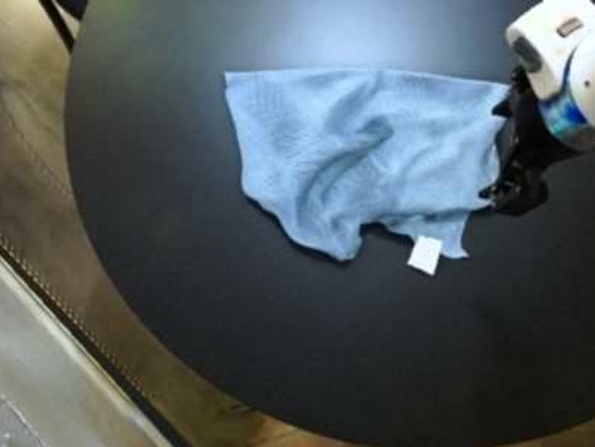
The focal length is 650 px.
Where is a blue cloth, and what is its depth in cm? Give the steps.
Location: (383, 171)
Edges: (344, 259), (369, 68)
Apparent size = sqrt((369 - 344)^2 + (259 - 68)^2) = 193 px
Physical size ≈ 28.7 cm
Distance from the camera = focal length * physical size / apparent size = 650 * 28.7 / 193 = 96.7 cm
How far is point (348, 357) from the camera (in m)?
0.897
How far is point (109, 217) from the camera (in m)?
0.993
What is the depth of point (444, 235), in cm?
91.3
